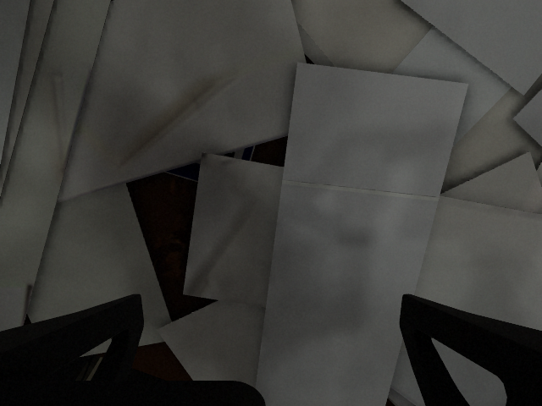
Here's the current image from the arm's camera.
Query: am i left of the spot at pixel 246,170
Yes or no?
Result: No
Query: left/right + up/down from the tool axis to the spot at pixel 185,58
Measure in mm. Count left and up as positive.
Result: +49, +97
Query: What's the fingertip-to-target distance if the target is the spot at pixel 261,79, in mm?
Result: 134
Query: Question for the scene: gripper goes 180 mm ahead in its facing direction — is the spot at pixel 246,170 still beyond it? Yes or no?
Result: No
Query: What is the projected distance from the fingertips to the spot at pixel 185,58 along the approach direction, in mm?
Result: 103
